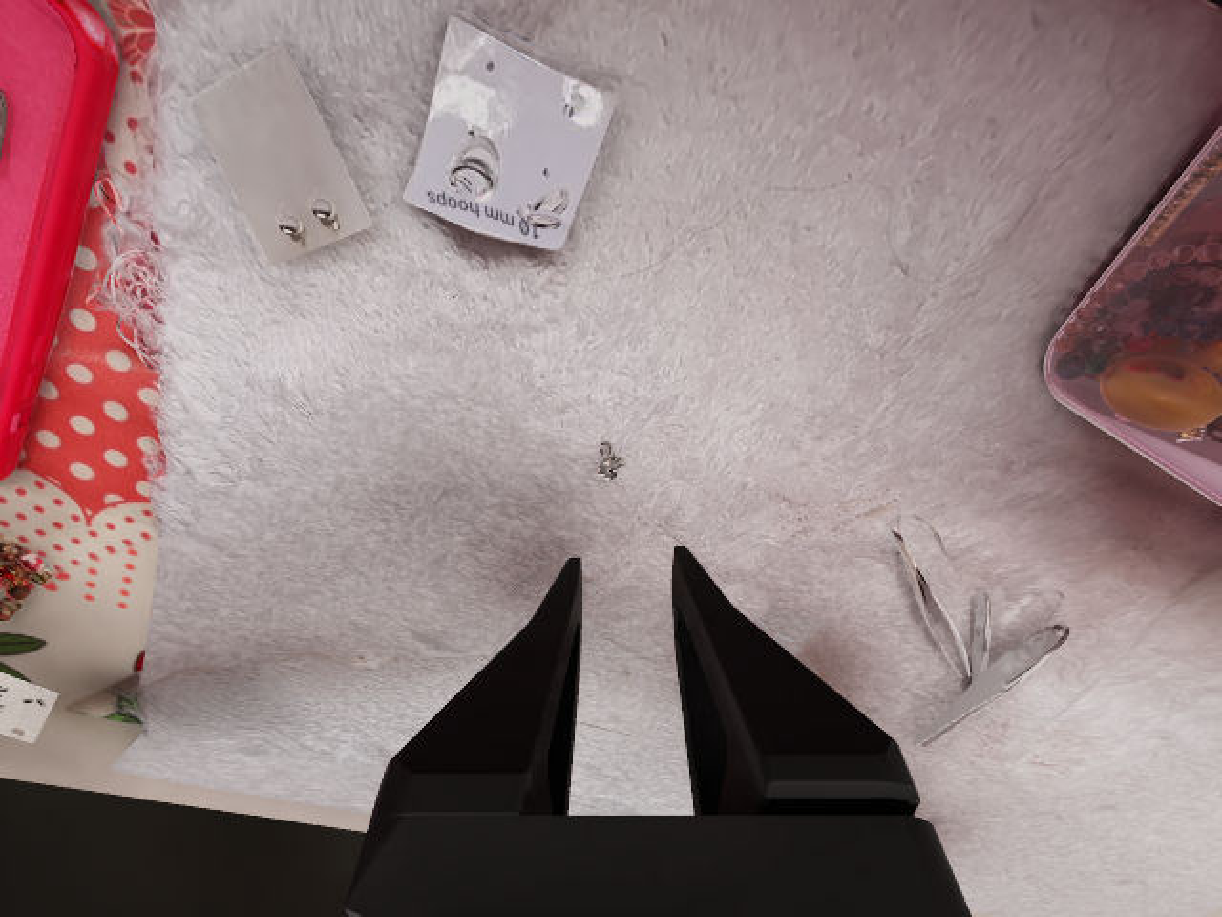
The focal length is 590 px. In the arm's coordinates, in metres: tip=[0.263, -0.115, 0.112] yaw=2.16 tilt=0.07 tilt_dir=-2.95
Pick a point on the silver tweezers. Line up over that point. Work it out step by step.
Silver tweezers: at (1024, 656)
Where the gripper would land: (619, 468)
Offset right in the image ≈ 0.156 m
Offset up in the image ≈ -0.080 m
Image right, in the arm's axes = (cos(yaw), sin(yaw)) = (cos(2.16), sin(2.16)) = (-0.556, 0.831)
Image up, in the arm's axes = (-sin(yaw), cos(yaw)) = (-0.831, -0.556)
Move = offset right * image right + offset up * image up = 0.156 * (-0.556, 0.831) + (-0.080) * (-0.831, -0.556) = (-0.020, 0.174) m
Target = tip + move = (0.263, -0.115) + (-0.020, 0.174) = (0.243, 0.059) m
Length of the move = sqrt((-0.020)^2 + 0.174^2) = 0.175 m
Lined up before the move (within 0.02 m)? 0.175 >= 0.02, so no
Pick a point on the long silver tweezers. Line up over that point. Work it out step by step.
Long silver tweezers: at (919, 593)
Where the gripper would land: (619, 468)
Offset right in the image ≈ 0.111 m
Offset up in the image ≈ -0.052 m
Image right, in the arm's axes = (cos(yaw), sin(yaw)) = (cos(2.16), sin(2.16)) = (-0.556, 0.831)
Image up, in the arm's axes = (-sin(yaw), cos(yaw)) = (-0.831, -0.556)
Move = offset right * image right + offset up * image up = 0.111 * (-0.556, 0.831) + (-0.052) * (-0.831, -0.556) = (-0.019, 0.121) m
Target = tip + move = (0.263, -0.115) + (-0.019, 0.121) = (0.244, 0.006) m
Length of the move = sqrt((-0.019)^2 + 0.121^2) = 0.122 m
Lined up before the move (within 0.02 m)? 0.122 >= 0.02, so no
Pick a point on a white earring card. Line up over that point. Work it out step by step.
White earring card: at (275, 165)
Where the gripper would land: (619, 468)
Offset right in the image ≈ -0.082 m
Offset up in the image ≈ 0.090 m
Image right, in the arm's axes = (cos(yaw), sin(yaw)) = (cos(2.16), sin(2.16)) = (-0.556, 0.831)
Image up, in the arm's axes = (-sin(yaw), cos(yaw)) = (-0.831, -0.556)
Move = offset right * image right + offset up * image up = -0.082 * (-0.556, 0.831) + 0.090 * (-0.831, -0.556) = (-0.029, -0.118) m
Target = tip + move = (0.263, -0.115) + (-0.029, -0.118) = (0.234, -0.233) m
Length of the move = sqrt((-0.029)^2 + (-0.118)^2) = 0.122 m
Lined up before the move (within 0.02 m)? 0.122 >= 0.02, so no
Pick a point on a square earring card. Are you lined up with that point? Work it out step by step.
Square earring card: at (476, 148)
Where the gripper would land: (619, 468)
Offset right in the image ≈ -0.035 m
Offset up in the image ≈ 0.093 m
Image right, in the arm's axes = (cos(yaw), sin(yaw)) = (cos(2.16), sin(2.16)) = (-0.556, 0.831)
Image up, in the arm's axes = (-sin(yaw), cos(yaw)) = (-0.831, -0.556)
Move = offset right * image right + offset up * image up = -0.035 * (-0.556, 0.831) + 0.093 * (-0.831, -0.556) = (-0.058, -0.081) m
Target = tip + move = (0.263, -0.115) + (-0.058, -0.081) = (0.205, -0.196) m
Length of the move = sqrt((-0.058)^2 + (-0.081)^2) = 0.100 m
Lined up (within 0.02 m)? 0.100 >= 0.02, so no
